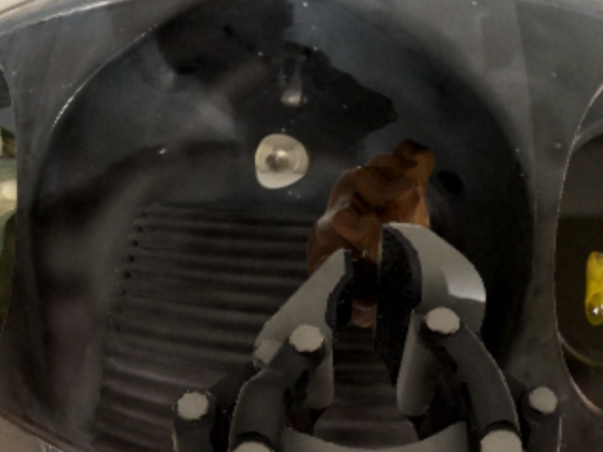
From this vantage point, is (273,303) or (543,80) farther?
(273,303)

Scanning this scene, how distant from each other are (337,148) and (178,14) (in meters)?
0.221

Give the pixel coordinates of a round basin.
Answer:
(17, 86)

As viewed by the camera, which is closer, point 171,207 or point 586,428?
point 586,428

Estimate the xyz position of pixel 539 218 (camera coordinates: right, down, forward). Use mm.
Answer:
(182, -1, 228)

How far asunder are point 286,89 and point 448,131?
0.178 metres

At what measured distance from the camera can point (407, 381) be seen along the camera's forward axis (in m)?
0.087

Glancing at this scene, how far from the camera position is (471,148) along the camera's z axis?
279 millimetres

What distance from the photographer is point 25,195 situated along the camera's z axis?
285 mm

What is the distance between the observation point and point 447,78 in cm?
24.5

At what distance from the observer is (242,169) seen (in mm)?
398

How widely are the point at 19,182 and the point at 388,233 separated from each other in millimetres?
375

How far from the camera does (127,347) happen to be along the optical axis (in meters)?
0.327

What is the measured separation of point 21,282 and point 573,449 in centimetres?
56.9

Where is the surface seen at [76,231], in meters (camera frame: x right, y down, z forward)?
(-0.250, 0.014, 0.339)

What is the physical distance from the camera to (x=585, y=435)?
0.220 metres

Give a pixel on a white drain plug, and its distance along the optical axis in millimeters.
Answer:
[290, 159], 392 millimeters

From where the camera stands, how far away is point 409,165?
22.2 cm

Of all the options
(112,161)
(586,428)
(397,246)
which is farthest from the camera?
(112,161)
